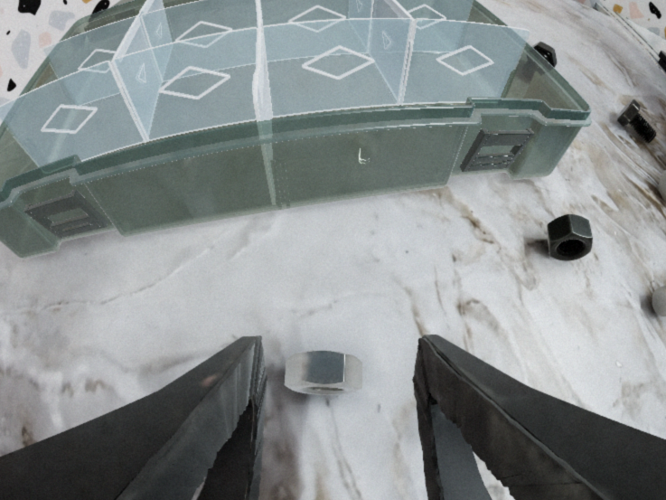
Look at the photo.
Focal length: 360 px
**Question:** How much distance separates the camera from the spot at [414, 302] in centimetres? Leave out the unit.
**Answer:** 13.7

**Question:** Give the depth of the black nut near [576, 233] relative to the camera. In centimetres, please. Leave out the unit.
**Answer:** 13.0

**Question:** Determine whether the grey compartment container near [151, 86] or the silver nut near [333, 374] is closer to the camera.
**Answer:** silver nut

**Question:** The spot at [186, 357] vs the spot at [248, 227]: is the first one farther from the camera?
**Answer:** No

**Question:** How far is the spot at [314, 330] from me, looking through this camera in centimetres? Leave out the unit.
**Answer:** 13.0

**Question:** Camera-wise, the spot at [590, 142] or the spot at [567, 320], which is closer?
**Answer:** spot at [567, 320]

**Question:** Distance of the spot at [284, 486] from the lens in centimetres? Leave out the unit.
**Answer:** 10.1

